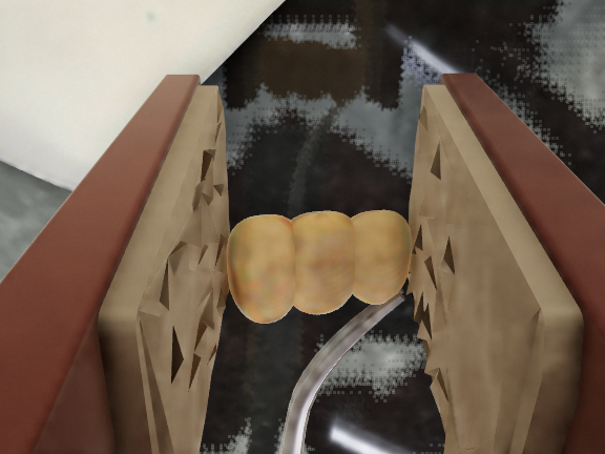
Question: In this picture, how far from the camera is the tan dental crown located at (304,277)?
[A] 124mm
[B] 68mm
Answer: B

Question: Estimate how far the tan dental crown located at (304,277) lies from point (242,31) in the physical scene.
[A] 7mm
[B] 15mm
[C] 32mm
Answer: C

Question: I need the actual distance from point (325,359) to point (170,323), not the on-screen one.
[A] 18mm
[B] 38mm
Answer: B

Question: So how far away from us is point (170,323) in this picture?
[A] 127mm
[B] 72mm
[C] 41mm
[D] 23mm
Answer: C

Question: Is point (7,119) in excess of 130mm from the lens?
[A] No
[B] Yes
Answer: A

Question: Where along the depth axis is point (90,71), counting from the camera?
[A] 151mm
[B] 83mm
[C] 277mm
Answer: B

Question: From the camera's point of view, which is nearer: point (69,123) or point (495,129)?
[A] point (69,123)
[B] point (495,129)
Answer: B

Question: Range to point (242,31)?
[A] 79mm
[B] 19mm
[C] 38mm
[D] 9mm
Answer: A

